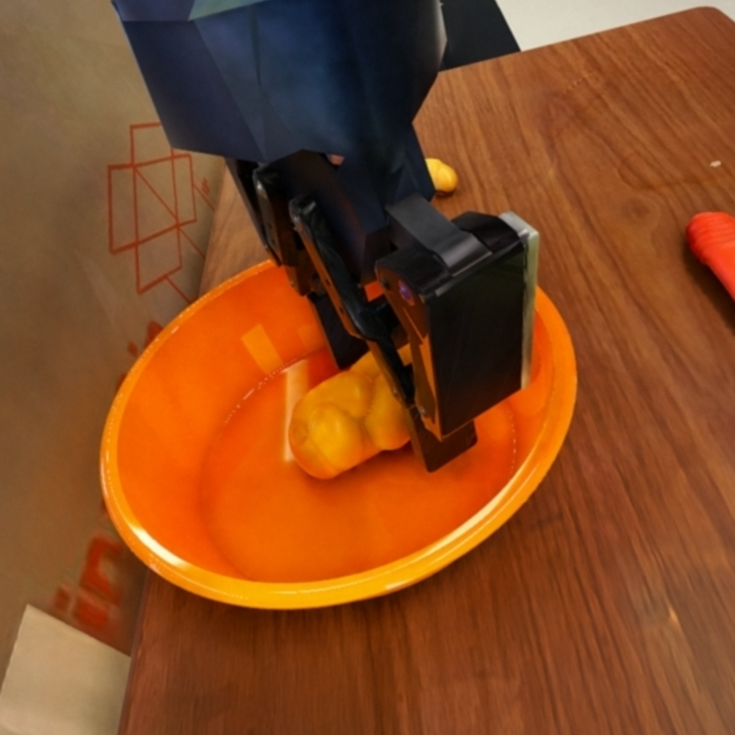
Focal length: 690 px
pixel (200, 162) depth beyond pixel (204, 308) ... 18.3 cm
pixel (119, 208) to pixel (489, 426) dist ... 22.3 cm
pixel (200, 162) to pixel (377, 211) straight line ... 33.9 cm
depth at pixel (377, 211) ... 16.0 cm
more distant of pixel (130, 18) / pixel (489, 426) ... pixel (489, 426)
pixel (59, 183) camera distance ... 31.1 cm
